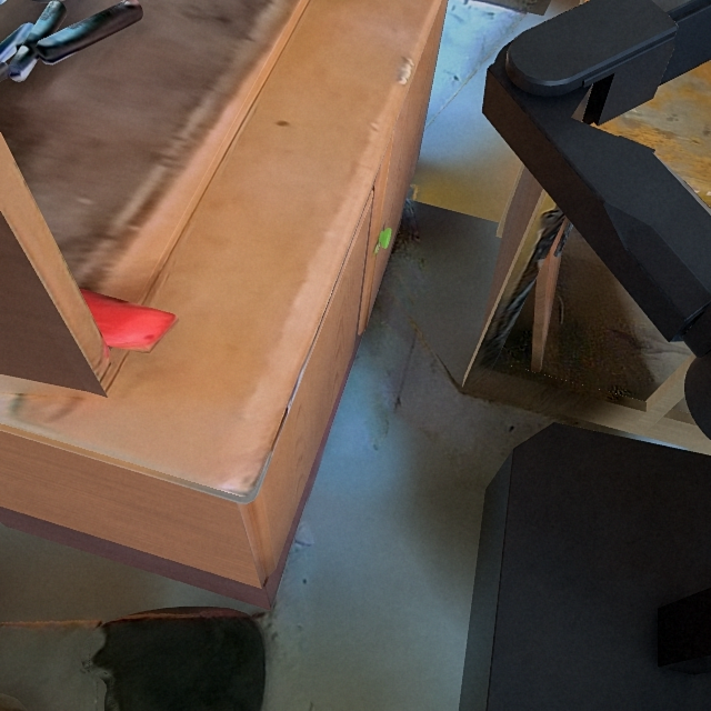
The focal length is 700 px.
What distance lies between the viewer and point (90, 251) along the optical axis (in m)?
0.599

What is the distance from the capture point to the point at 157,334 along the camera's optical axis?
0.550m

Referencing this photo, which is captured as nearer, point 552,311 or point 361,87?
point 361,87

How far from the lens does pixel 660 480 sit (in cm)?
111.3

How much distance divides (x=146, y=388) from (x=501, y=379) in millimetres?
924

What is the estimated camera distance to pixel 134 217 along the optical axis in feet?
2.034

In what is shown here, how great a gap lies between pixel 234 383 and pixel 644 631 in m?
0.757

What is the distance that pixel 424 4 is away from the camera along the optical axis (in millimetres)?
849

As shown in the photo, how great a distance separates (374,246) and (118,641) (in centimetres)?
75.7

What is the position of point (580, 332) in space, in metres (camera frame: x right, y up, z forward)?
(0.461, 0.047, 1.435)

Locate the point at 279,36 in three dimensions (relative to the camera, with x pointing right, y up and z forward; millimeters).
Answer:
(-82, 342, 750)

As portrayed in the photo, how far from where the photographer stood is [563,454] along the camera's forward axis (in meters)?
1.125

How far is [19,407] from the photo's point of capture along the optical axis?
56.4 centimetres

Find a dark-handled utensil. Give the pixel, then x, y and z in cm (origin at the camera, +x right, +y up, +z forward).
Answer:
(98,30), at (-26.1, 33.0, 71.1)

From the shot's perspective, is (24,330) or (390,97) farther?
(390,97)

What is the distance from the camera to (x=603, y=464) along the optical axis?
1.121m

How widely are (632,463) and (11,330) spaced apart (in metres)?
0.950

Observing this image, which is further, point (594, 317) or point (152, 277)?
point (594, 317)
